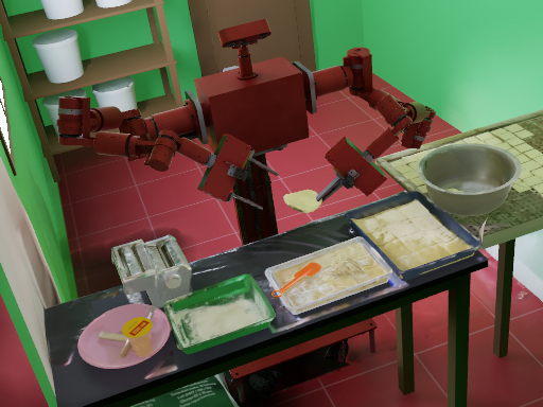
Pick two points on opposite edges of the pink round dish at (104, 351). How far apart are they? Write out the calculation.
Actual size: about 23.1 cm
Edge pixels: (78, 351), (167, 322)
Apparent size = sqrt((167 - 78)^2 + (351 - 322)^2) = 94 px
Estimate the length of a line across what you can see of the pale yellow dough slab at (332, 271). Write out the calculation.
Actual size: about 25.3 cm
Edge pixels: (289, 287), (373, 257)
Apparent size = sqrt((373 - 289)^2 + (287 - 257)^2) = 89 px
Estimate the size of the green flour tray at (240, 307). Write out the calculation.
Actual size: about 25.9 cm
Edge pixels: (170, 329), (266, 297)
Apparent size = sqrt((266 - 170)^2 + (329 - 297)^2) = 101 px
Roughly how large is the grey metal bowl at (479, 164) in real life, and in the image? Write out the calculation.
Actual size: about 26.2 cm
Edge pixels: (422, 179), (516, 179)
Apparent size = 516 - 422 = 94 px
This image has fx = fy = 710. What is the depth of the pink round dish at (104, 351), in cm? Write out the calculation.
Distance from the camera = focal length * actual size / apparent size = 710 * 23.1 / 94 = 174.5 cm
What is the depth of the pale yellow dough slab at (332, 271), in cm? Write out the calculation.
Distance from the camera = focal length * actual size / apparent size = 710 * 25.3 / 89 = 201.8 cm
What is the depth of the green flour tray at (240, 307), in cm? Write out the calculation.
Distance from the camera = focal length * actual size / apparent size = 710 * 25.9 / 101 = 182.1 cm
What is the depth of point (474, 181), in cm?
222.9
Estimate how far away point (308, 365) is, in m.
2.665
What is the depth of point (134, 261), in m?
1.902
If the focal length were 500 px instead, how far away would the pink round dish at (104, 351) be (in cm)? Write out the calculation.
Distance from the camera = focal length * actual size / apparent size = 500 * 23.1 / 94 = 122.9 cm
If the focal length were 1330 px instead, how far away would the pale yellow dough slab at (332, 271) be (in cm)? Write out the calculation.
Distance from the camera = focal length * actual size / apparent size = 1330 * 25.3 / 89 = 378.1 cm
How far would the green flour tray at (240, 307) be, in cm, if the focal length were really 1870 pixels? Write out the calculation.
Distance from the camera = focal length * actual size / apparent size = 1870 * 25.9 / 101 = 479.5 cm
